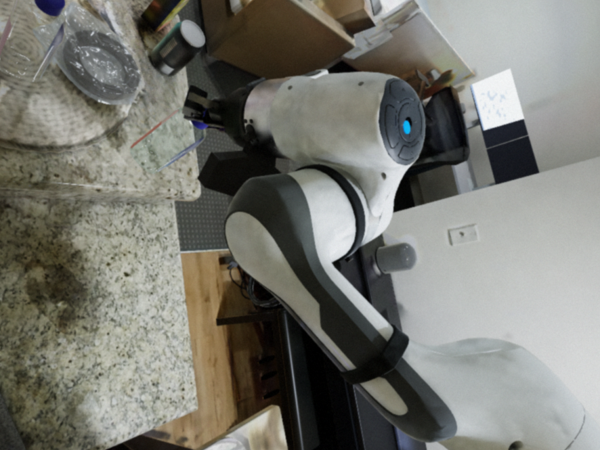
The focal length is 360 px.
Can you estimate how far the black canister at (175, 44) is from the clear water bottle at (39, 32)? (Unit: centimeters) Reply in plain English.
Around 27.5 cm, point to point.

What's the range from the camera to the grey rounded cylinder at (389, 258)? (Unit: centimeters) Reply in plain English.
Maybe 162.2 cm.

Is distance camera to the clear water bottle at (39, 32) smaller than 20 cm?
nope

So how far away from us is the black canister at (175, 44) in this picture? (Unit: centimeters) Reply in plain English.
The black canister at (175, 44) sits about 72.9 cm away.

What is the distance between the camera and the plastic wrapped grey disc at (101, 53)? (Unit: centimeters) Reply in plain English.
The camera is 66.9 cm from the plastic wrapped grey disc at (101, 53).

What's farther from the viewpoint: the surface at (174, 274) or the surface at (468, 399)? Reply in plain English.
The surface at (174, 274).

